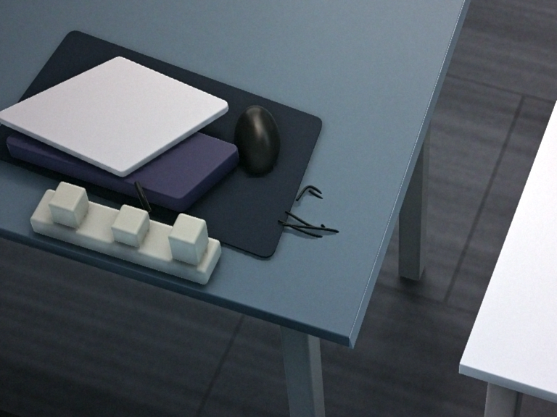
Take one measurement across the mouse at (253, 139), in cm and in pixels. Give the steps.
Actual size: about 6.1 cm
Opposite edges: (234, 139), (280, 139)
Size in pixels = 280 - 234 = 46 px
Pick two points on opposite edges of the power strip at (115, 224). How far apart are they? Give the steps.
Actual size: about 24.8 cm
Opposite edges: (40, 201), (218, 257)
Size in pixels = sqrt((218 - 40)^2 + (257 - 201)^2) = 187 px
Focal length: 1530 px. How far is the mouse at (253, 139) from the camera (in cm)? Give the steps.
Depth = focal length * actual size / size in pixels = 1530 * 6.1 / 46 = 202.9 cm
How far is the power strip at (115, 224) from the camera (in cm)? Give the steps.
Depth = focal length * actual size / size in pixels = 1530 * 24.8 / 187 = 202.9 cm
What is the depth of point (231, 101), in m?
2.070
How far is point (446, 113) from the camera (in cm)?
295.4
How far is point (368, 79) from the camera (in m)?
2.084
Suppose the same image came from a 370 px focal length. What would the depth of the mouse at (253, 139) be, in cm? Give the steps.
Depth = focal length * actual size / size in pixels = 370 * 6.1 / 46 = 49.1 cm
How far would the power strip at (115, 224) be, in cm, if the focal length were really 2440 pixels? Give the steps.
Depth = focal length * actual size / size in pixels = 2440 * 24.8 / 187 = 323.6 cm
